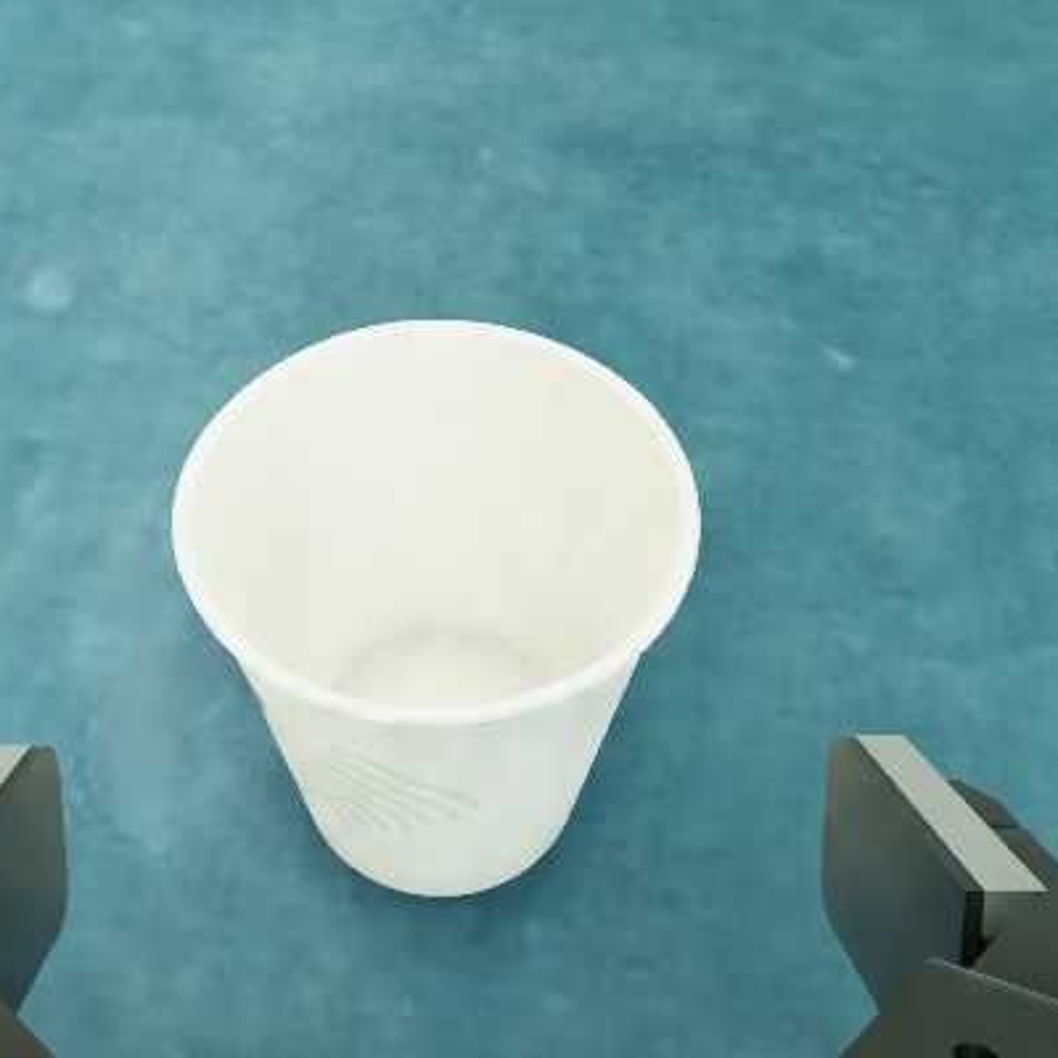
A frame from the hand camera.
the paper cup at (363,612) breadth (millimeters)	71
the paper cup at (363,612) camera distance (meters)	0.26
